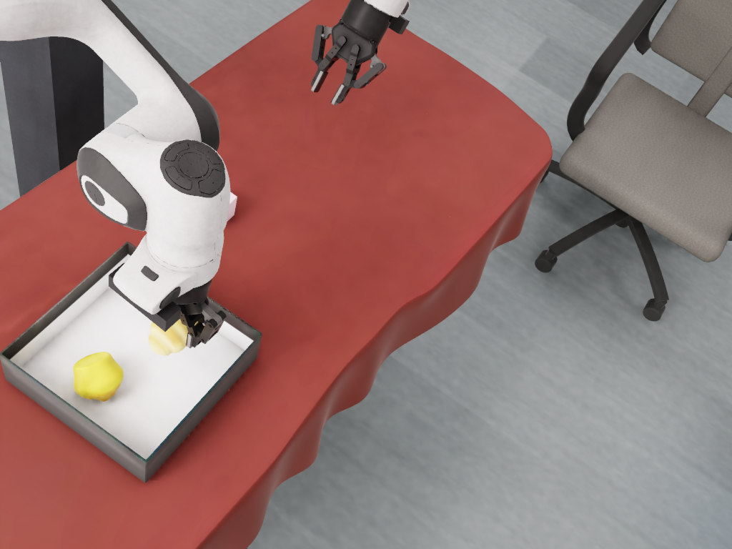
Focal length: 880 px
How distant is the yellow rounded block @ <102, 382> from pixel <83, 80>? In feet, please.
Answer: ~2.8 feet.
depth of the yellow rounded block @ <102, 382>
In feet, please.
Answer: ~3.9 feet.
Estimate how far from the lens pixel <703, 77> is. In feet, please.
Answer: ~8.1 feet.
